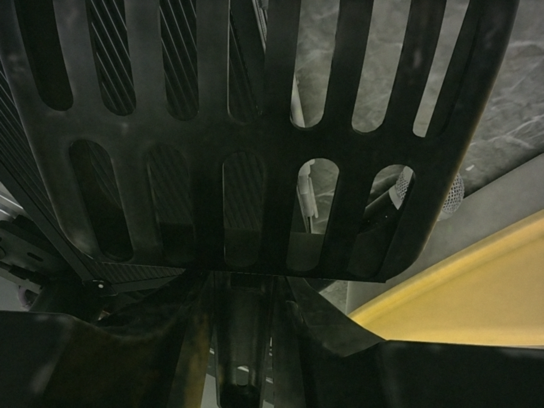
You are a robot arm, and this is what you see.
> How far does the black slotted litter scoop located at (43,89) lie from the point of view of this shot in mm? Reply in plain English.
Estimated at 82 mm.
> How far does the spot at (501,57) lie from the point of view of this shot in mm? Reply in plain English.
Estimated at 64 mm.
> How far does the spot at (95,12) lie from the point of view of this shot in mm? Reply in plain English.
Estimated at 185 mm.
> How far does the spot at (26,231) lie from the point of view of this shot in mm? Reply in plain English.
Estimated at 351 mm.
